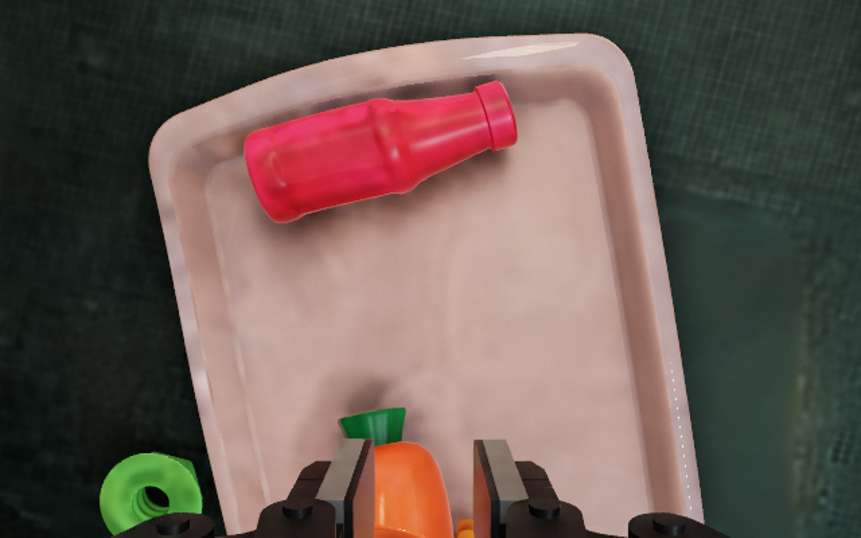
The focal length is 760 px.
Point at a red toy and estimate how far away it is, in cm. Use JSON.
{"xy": [467, 127], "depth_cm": 21.8}
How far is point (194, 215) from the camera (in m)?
0.239
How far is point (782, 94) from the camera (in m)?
0.243
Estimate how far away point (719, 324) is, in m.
0.250
